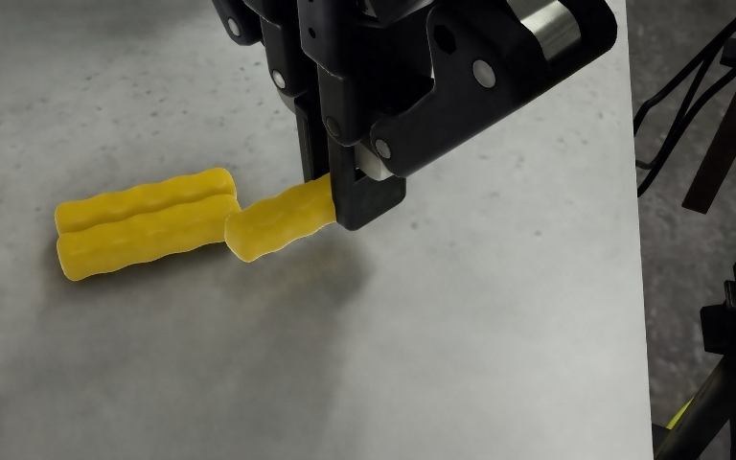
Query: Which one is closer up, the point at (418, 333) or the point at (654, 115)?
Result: the point at (418, 333)
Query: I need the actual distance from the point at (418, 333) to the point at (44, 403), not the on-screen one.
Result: ~10.0 centimeters
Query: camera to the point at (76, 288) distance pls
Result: ~25.1 centimeters
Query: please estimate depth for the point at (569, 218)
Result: ~27.9 centimeters
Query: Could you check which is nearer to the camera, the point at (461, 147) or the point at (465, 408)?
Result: the point at (465, 408)
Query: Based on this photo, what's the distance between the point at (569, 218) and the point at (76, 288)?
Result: ~15.0 centimeters
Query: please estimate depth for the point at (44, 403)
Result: ~22.6 centimeters
